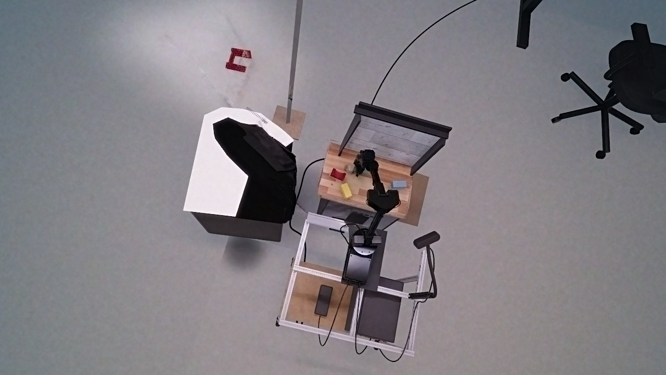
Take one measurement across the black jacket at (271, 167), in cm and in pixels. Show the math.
True size: about 47.1 cm
Edges: (229, 117), (296, 197)
Size in pixels = sqrt((296 - 229)^2 + (197 - 117)^2) = 104 px
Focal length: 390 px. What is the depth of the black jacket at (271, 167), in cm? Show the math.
Depth = focal length * true size / size in pixels = 390 * 47.1 / 104 = 176.6 cm
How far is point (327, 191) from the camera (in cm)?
166.4
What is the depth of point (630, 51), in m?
2.252
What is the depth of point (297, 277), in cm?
189.8
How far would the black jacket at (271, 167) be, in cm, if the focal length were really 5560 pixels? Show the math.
Depth = focal length * true size / size in pixels = 5560 * 47.1 / 104 = 2518.0 cm
